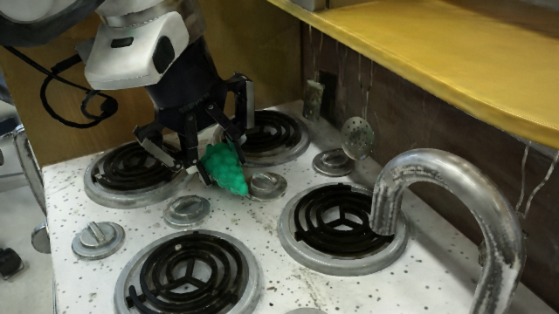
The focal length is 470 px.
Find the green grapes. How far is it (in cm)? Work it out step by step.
Pixel: (219, 160)
Edges: (212, 177), (239, 162)
Apparent size = √((239 − 212)² + (177 − 162)²) = 31 px
True size ≈ 3.6 cm
Distance from the camera = focal length × true size ÷ apparent size = 470 × 3.6 ÷ 31 = 54.6 cm
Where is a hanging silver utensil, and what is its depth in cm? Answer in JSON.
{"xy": [368, 146], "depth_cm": 48.6}
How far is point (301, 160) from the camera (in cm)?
59.6
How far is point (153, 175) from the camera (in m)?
0.551
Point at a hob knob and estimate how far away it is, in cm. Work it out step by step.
Pixel: (272, 184)
Edges: (250, 182), (280, 182)
Apparent size = 280 − 250 = 30 px
True size ≈ 3.5 cm
Distance from the camera = focal length × true size ÷ apparent size = 470 × 3.5 ÷ 30 = 54.8 cm
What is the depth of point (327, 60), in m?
0.630
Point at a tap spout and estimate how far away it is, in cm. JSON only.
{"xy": [465, 177], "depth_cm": 24.3}
